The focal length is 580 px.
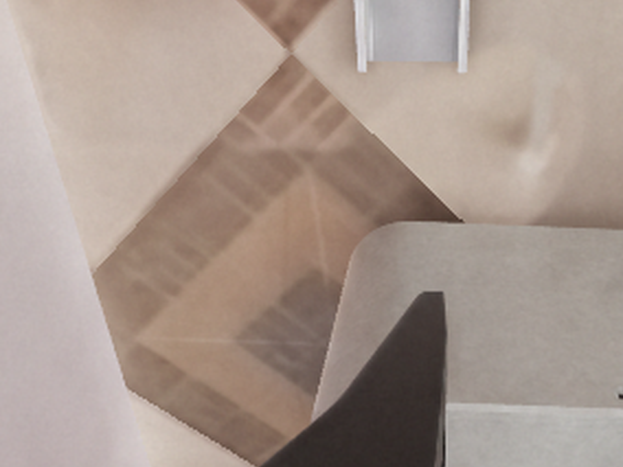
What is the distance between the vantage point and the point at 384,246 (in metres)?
0.411

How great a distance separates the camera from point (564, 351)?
294mm

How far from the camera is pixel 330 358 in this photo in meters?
0.344

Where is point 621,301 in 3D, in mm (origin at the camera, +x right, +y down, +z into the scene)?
(193, 42, 327)

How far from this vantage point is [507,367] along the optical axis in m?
0.288

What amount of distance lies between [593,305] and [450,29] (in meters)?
0.227

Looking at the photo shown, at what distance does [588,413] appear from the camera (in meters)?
0.257

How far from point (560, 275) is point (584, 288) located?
1.9 centimetres

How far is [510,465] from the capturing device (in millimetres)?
284

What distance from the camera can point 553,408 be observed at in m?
0.261

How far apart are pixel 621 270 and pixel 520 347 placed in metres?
0.115

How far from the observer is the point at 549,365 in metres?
0.286

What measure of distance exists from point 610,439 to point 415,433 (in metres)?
0.287

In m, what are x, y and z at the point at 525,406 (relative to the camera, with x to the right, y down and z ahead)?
(0.105, 0.085, 0.264)

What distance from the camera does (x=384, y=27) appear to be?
16.89 inches

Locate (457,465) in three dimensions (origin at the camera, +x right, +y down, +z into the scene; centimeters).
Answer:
(7.7, 12.3, 29.0)
